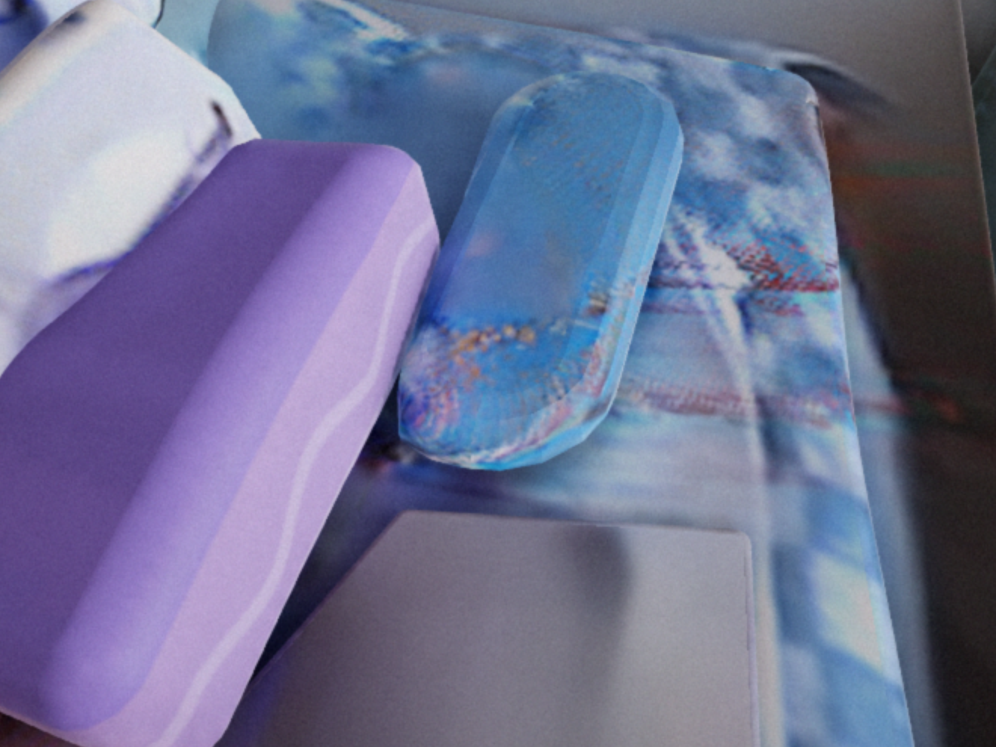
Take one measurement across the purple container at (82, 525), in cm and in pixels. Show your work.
True span: about 7.4 cm
Opposite edges: (22, 349), (334, 502)
Apparent span = sqrt((334 - 22)^2 + (502 - 349)^2) = 347 px
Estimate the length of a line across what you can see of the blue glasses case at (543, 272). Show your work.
True span: about 5.9 cm
Opposite edges: (443, 244), (642, 300)
Apparent span = sqrt((642 - 443)^2 + (300 - 244)^2) = 207 px
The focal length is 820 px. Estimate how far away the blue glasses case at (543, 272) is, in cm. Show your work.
Depth = focal length * true span / apparent span = 820 * 5.9 / 207 = 23.4 cm
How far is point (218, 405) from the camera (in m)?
0.160
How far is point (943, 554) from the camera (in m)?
0.212
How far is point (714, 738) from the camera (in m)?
0.178
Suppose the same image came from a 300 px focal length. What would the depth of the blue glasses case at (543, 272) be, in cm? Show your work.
Depth = focal length * true span / apparent span = 300 * 5.9 / 207 = 8.6 cm
